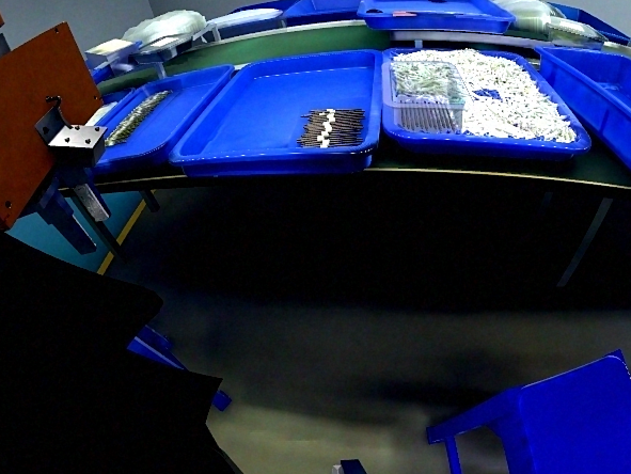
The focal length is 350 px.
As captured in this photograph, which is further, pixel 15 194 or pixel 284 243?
pixel 284 243

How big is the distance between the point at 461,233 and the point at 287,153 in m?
1.118

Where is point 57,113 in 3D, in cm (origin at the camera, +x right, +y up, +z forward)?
(-17.5, 8.8, 18.6)

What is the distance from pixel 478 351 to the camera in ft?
3.306

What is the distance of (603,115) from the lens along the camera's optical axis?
417 mm

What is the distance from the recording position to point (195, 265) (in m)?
1.444

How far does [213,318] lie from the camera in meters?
1.245

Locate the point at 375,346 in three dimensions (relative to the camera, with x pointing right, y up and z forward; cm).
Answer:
(19.5, -34.9, 108.5)

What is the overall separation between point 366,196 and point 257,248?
53.8 centimetres

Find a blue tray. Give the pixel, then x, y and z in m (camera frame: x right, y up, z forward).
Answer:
[262, 110], at (-0.096, 0.235, 0.619)

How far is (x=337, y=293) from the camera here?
1.248 m

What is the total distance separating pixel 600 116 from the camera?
0.426 meters

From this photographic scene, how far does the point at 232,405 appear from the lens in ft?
3.297

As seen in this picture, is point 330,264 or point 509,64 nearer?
point 509,64

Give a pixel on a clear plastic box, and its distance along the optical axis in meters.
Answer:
[440,75], 0.521 meters

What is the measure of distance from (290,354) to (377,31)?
102.2 centimetres

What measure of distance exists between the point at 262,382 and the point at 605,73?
4.213ft

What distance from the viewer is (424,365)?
1.012 m

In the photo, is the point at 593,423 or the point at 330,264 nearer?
the point at 593,423
